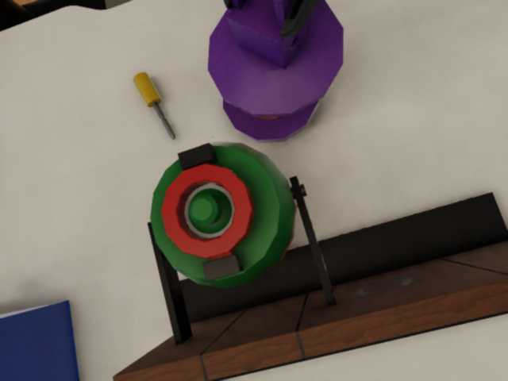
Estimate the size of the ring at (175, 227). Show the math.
True size ≈ 6.2 cm
Edges: (195, 255), (220, 166)
Size in the image = √((220 − 195)² + (255 − 166)²) = 92 px
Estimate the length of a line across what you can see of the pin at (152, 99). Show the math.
True size ≈ 8.4 cm
Edges: (138, 73), (174, 139)
Size in the image = √((174 − 138)² + (139 − 73)²) = 75 px
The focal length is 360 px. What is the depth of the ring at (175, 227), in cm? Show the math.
Depth = focal length × true size / size in the image = 360 × 6.2 / 92 = 24.3 cm
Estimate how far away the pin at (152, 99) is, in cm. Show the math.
Depth = focal length × true size / size in the image = 360 × 8.4 / 75 = 40.3 cm
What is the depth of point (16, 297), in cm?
42.9
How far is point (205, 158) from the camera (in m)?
0.254
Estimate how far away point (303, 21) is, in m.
0.209
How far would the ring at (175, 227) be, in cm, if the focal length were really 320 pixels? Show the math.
Depth = focal length × true size / size in the image = 320 × 6.2 / 92 = 21.6 cm
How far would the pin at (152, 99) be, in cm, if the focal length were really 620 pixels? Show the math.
Depth = focal length × true size / size in the image = 620 × 8.4 / 75 = 69.4 cm
